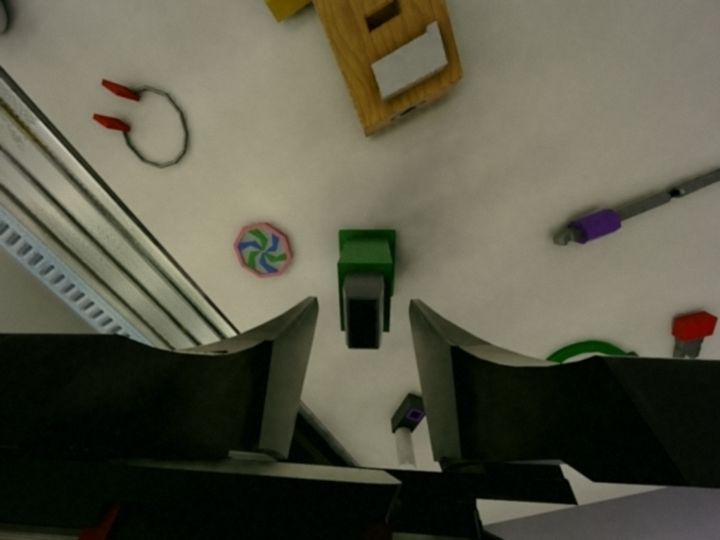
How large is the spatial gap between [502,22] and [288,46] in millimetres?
130

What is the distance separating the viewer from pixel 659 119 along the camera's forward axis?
0.515 ft

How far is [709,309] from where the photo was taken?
0.205m

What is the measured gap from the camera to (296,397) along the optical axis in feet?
0.373

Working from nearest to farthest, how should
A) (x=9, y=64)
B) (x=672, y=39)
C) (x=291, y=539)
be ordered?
1. (x=291, y=539)
2. (x=672, y=39)
3. (x=9, y=64)

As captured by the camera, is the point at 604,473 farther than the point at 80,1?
No

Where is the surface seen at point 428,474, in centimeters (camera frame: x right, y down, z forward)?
(1.8, 5.3, 6.2)

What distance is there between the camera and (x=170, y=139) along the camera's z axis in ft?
0.581

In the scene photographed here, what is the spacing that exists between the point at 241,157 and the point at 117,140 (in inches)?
3.68

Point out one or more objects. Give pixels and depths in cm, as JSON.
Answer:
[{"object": "spindle", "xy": [578, 231], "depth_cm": 17.2}, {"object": "octagonal swirl disc", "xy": [258, 242], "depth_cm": 19.9}, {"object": "crank", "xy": [406, 454], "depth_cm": 22.9}, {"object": "flue", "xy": [363, 320], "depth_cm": 15.3}]

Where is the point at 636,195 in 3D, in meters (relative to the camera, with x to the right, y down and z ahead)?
(0.201, -0.054, 0.175)

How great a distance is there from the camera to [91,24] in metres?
0.154

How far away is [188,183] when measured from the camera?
18.8cm

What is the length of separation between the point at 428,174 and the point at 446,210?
1.22 inches

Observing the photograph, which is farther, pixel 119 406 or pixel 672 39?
pixel 672 39

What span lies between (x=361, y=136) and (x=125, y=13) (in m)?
0.163

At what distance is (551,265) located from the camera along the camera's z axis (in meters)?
0.198

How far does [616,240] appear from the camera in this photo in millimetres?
187
